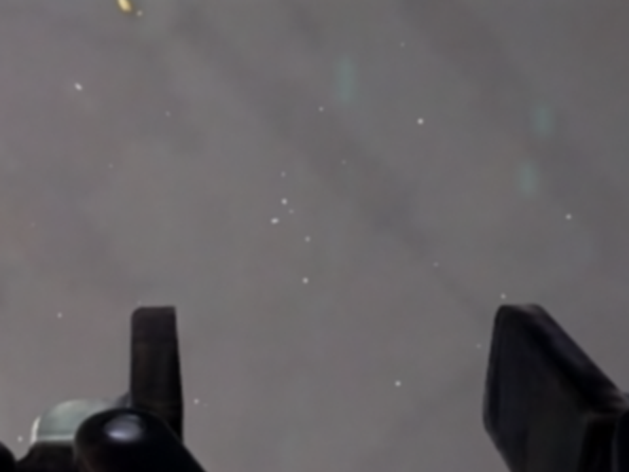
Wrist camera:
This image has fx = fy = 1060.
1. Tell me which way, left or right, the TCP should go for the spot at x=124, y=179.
The answer is left.
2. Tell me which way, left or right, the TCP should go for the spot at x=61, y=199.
The answer is left.
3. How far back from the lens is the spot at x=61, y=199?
Roughly 0.296 meters from the viewpoint.
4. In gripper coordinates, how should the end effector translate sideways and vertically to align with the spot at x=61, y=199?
Shift 0.053 meters to the left and 0.018 meters down.
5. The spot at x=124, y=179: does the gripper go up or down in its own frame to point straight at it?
It's down in the gripper's frame.
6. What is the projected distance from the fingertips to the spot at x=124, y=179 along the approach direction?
The spot at x=124, y=179: 0.130 meters.
